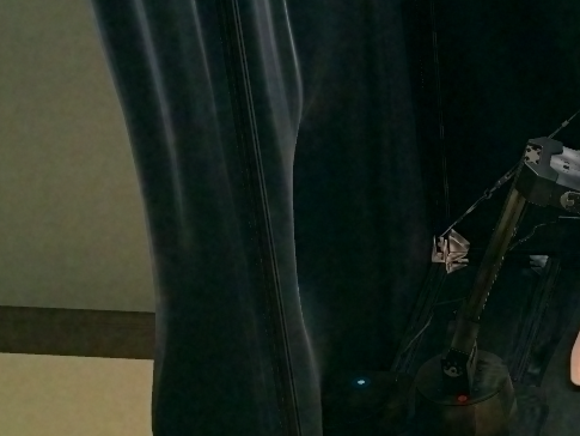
- Would pixel <322, 168> be more than 6 m from the camera in this shot? Write 1 for yes and 0 for no.
- 0
- Which is farther from the spot the photo was taken from, pixel <470, 52> or pixel <166, 237>?
- pixel <470, 52>
- Let me know the depth of pixel <555, 382>.
- roughly 4.42 m
- How much distance separates the camera from pixel <288, 271>?
- roughly 3.96 m
- Along the viewing direction, how far away is pixel <578, 326>?
- roughly 4.53 m
- What's the camera's distance to pixel <303, 194>?
- roughly 4.30 m
- If you measured straight from pixel <303, 194> to pixel <555, 382> with a ruler, what would you get?
- roughly 0.45 m
